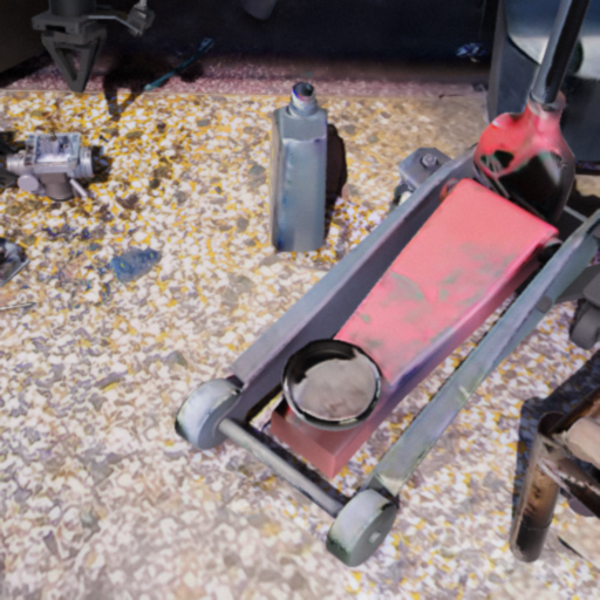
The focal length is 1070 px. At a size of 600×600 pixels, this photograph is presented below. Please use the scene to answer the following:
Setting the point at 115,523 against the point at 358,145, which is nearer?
the point at 115,523

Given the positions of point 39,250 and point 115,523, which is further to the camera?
point 39,250

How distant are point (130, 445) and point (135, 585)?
0.546 feet

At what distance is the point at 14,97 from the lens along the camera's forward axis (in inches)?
61.45

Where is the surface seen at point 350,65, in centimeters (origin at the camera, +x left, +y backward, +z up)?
(-7.7, -162.3, 35.6)

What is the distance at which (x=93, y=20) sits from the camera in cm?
132.6

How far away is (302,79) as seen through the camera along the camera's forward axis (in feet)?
5.249

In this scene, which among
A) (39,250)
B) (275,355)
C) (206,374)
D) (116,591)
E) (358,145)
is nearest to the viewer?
(116,591)

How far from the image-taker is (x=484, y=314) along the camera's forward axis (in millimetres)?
1203

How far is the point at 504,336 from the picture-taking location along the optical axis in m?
1.154

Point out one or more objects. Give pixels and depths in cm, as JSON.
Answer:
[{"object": "grey carburetor", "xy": [47, 171], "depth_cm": 137.6}, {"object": "brown chair", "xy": [547, 475], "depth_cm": 100.5}, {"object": "grey oil bottle", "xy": [302, 155], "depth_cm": 126.7}, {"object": "red floor jack", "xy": [441, 229], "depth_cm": 124.0}]

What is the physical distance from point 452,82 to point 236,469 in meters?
0.725

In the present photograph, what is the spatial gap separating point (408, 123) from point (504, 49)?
21.0 centimetres

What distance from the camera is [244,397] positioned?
1173mm

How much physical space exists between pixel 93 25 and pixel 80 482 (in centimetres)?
56.5

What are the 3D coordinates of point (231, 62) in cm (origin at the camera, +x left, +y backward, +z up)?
(10.4, -162.0, 35.9)

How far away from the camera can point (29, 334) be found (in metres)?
1.295

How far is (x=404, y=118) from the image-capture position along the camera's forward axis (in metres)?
1.550
